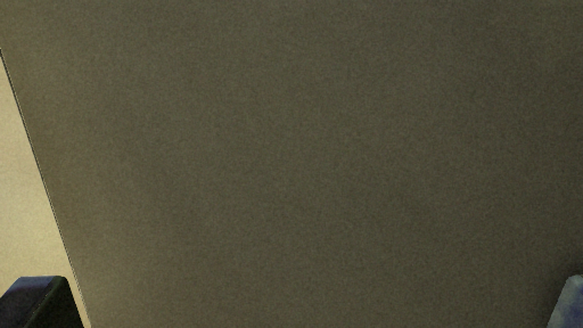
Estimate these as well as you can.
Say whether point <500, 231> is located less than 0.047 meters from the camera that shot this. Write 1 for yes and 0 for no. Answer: 0
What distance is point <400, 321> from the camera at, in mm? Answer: 97
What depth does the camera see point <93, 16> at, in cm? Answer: 11.9
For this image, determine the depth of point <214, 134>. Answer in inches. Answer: 4.3
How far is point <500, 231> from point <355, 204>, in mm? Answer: 30
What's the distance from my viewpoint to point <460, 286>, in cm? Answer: 8.4
